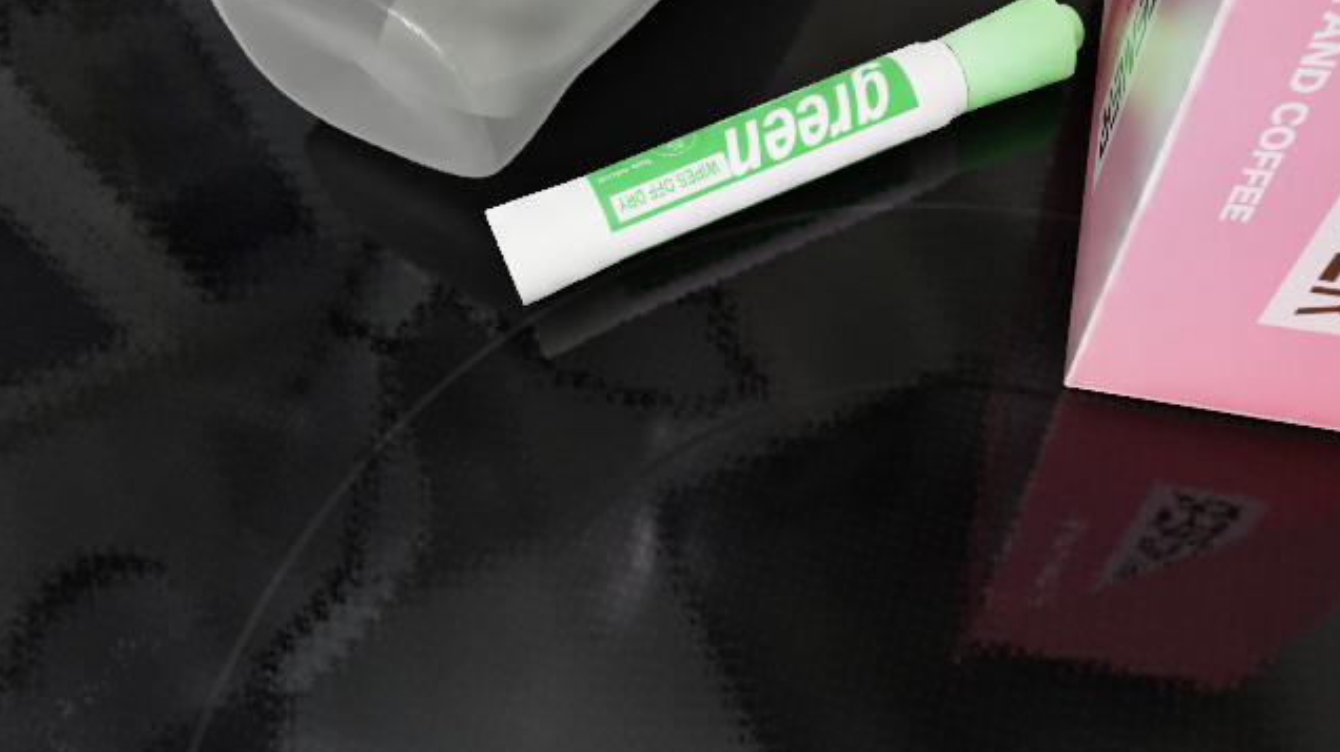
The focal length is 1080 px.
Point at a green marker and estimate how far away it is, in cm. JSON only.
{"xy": [850, 125], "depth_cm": 20.2}
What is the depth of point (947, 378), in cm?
18.8
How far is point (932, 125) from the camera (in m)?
0.209
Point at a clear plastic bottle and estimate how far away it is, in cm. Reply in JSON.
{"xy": [496, 9], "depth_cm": 18.9}
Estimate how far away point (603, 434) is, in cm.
18.9
